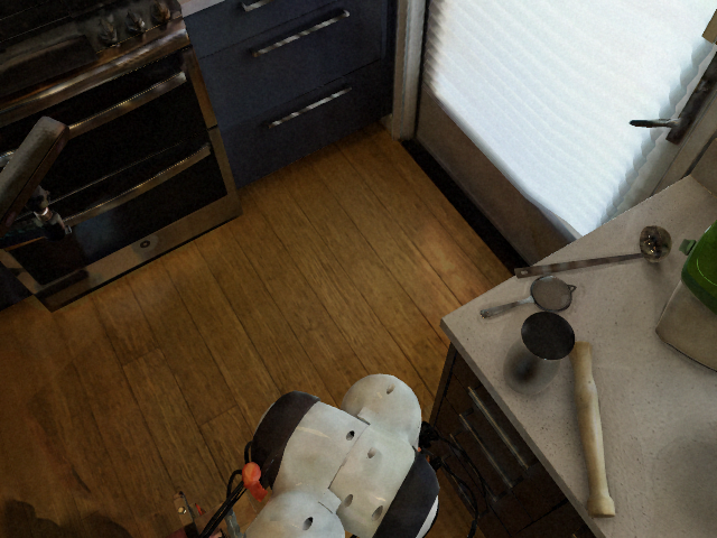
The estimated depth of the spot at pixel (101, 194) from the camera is 6.1 feet.
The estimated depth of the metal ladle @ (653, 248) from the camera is 3.9 feet.
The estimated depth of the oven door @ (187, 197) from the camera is 6.8 feet.
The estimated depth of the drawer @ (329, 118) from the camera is 7.5 feet.
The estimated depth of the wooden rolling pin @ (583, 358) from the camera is 3.4 feet.
